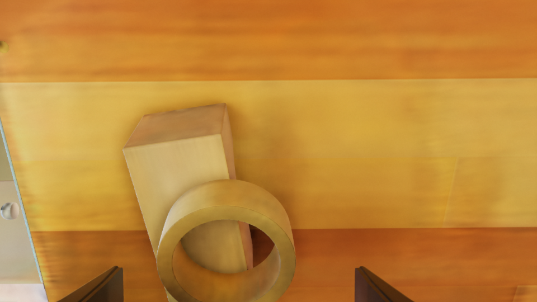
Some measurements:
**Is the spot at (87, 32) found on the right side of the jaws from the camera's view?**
No

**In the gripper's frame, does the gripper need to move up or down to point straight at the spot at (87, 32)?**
Shift up.

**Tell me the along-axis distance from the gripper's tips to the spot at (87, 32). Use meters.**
The spot at (87, 32): 0.017m.

